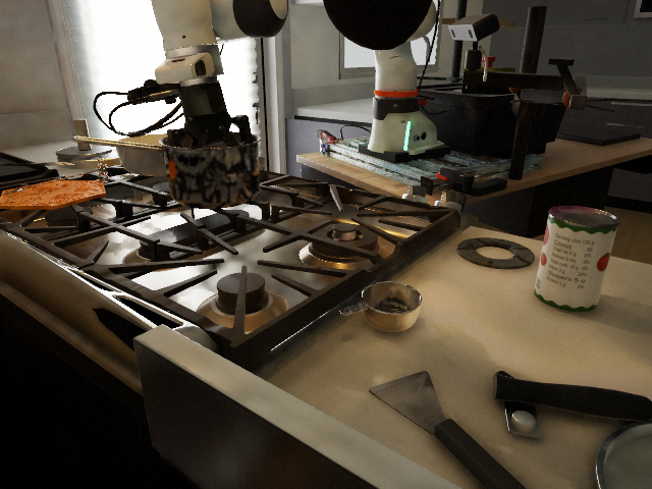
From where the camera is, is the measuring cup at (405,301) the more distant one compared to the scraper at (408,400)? Yes.
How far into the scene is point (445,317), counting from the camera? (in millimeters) 553 mm.
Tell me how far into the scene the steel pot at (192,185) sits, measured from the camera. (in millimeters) 762 mm.
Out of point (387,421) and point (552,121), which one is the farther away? Point (552,121).
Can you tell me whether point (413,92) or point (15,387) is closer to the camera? Point (15,387).
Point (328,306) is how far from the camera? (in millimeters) 518 mm.
